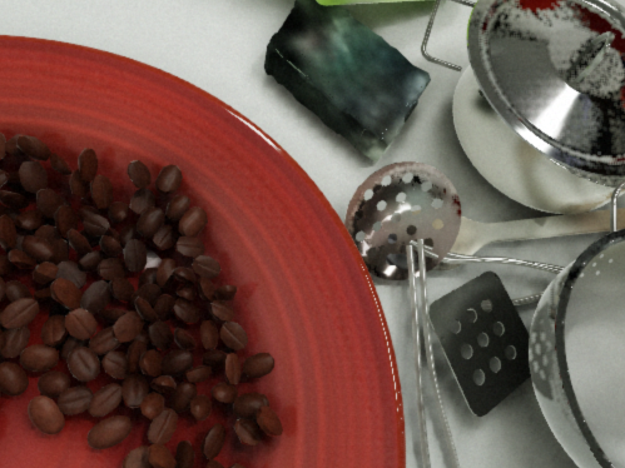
For the log: distance between the dark beans @ (68, 397) and point (49, 354)?
0.014 metres.
what is distance of the dark beans @ (68, 397) to the camera
0.139 metres.
How far away from the viewer does point (573, 168) sit?
0.171 metres.
How far does the camera sit from point (536, 434)?
0.173 metres.
Which is more close to camera, point (49, 354) or point (540, 180)?
Point (49, 354).
From where the camera is, is point (147, 288) the more distant one compared to point (291, 18)?
No.
Estimate the distance that separates point (147, 288) and point (291, 18).
0.130 metres.
